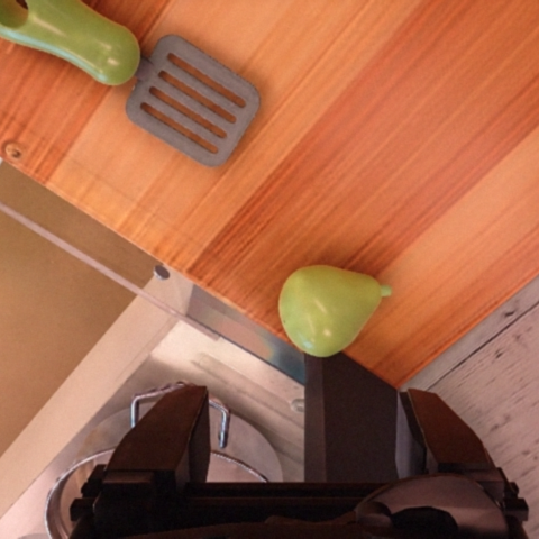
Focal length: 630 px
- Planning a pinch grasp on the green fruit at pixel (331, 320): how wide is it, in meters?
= 0.033
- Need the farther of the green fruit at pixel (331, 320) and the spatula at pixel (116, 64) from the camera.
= green fruit
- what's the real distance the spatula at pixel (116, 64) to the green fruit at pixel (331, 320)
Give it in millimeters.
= 108
